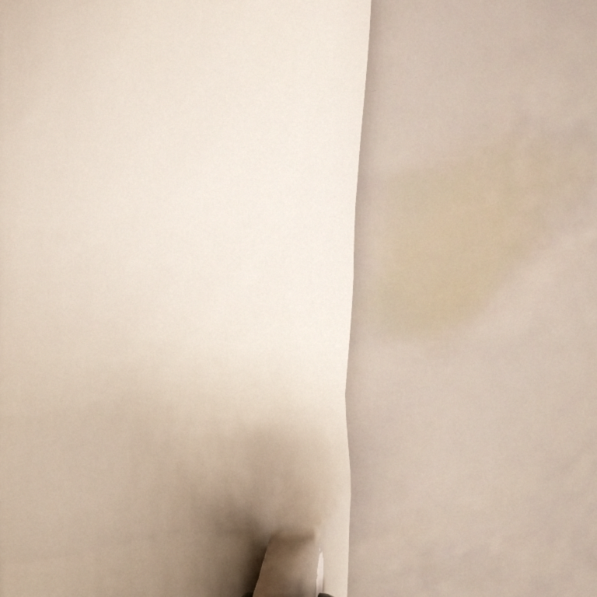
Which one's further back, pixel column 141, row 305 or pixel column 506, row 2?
pixel column 506, row 2
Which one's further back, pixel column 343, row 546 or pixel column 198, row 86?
pixel column 343, row 546
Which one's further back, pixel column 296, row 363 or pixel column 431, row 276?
pixel column 431, row 276
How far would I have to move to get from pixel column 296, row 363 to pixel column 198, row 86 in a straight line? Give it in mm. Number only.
47
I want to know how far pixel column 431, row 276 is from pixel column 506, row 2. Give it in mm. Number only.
55
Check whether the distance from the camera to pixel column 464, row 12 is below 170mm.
Yes
